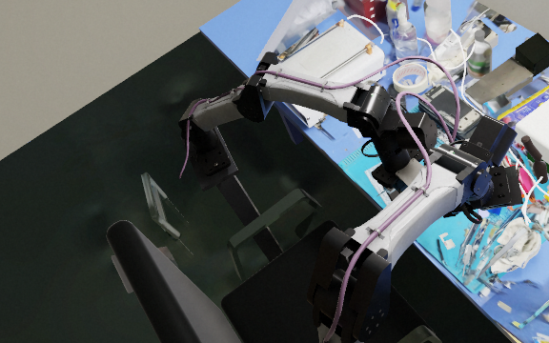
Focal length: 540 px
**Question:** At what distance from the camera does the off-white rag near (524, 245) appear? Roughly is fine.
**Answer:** The distance between the lens and the off-white rag near (524, 245) is 41 inches.

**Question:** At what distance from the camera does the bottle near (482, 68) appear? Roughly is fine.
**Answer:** The distance between the lens and the bottle near (482, 68) is 52 inches.

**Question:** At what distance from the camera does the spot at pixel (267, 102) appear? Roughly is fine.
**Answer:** The distance between the lens and the spot at pixel (267, 102) is 44 inches.

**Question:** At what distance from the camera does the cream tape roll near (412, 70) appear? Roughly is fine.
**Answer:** The distance between the lens and the cream tape roll near (412, 70) is 56 inches.

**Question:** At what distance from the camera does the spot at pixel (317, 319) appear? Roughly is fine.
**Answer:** The distance between the lens and the spot at pixel (317, 319) is 28 inches.

